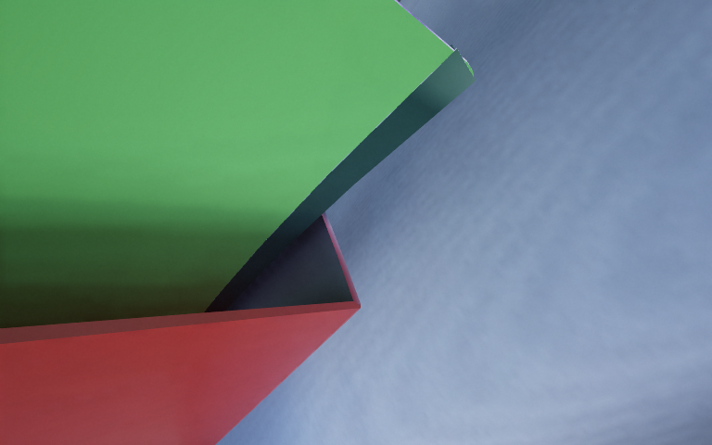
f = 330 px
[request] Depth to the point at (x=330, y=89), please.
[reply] 63 millimeters
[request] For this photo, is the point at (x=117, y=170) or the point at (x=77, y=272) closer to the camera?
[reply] the point at (x=117, y=170)
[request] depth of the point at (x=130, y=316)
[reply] 127 millimeters
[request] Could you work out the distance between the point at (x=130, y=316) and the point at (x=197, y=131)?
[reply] 103 millimeters
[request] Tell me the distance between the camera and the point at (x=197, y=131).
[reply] 61 millimeters
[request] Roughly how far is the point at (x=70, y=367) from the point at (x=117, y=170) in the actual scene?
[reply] 38 millimeters
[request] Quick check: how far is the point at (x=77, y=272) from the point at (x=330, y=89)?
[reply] 84 millimeters
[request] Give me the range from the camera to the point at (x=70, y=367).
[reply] 62 millimeters
